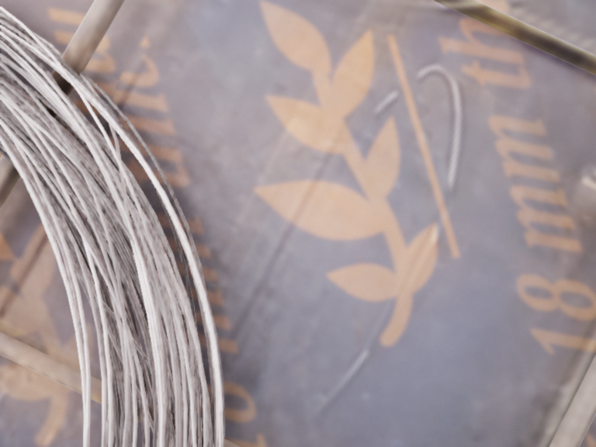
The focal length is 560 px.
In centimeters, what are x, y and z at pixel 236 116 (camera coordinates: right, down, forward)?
(-3.1, -5.4, 28.5)

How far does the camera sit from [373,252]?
0.283 metres

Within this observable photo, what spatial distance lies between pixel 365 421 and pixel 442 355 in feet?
0.166

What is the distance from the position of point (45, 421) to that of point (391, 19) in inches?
10.50

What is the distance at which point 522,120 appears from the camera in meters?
0.284

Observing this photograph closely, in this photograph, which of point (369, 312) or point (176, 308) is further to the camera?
point (369, 312)

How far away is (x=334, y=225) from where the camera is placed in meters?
0.283

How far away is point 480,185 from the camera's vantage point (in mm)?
283

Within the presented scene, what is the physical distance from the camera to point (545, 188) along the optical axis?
0.928 ft

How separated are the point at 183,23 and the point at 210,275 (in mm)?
129

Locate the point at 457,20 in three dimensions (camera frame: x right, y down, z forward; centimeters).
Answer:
(8.1, -10.3, 28.5)

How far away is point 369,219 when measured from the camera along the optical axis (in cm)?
28.3

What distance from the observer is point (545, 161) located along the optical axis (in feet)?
0.929

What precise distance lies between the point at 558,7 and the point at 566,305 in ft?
0.492

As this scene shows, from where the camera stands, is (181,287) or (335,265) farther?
(335,265)

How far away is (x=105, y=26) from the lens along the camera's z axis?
0.860 feet
